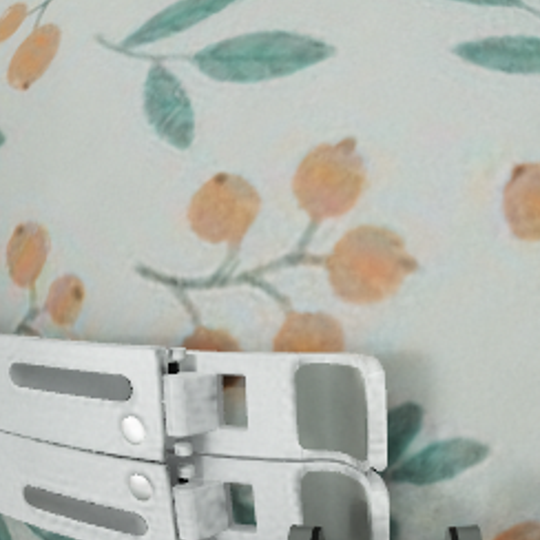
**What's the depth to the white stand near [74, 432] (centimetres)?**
12.5 cm

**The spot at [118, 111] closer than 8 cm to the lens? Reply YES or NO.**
NO

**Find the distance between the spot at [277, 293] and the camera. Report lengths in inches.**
5.1 in

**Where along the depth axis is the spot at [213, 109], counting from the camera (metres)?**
0.141 m

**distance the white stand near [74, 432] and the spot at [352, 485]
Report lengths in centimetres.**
7.8 cm

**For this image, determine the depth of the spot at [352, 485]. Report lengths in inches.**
4.4 in

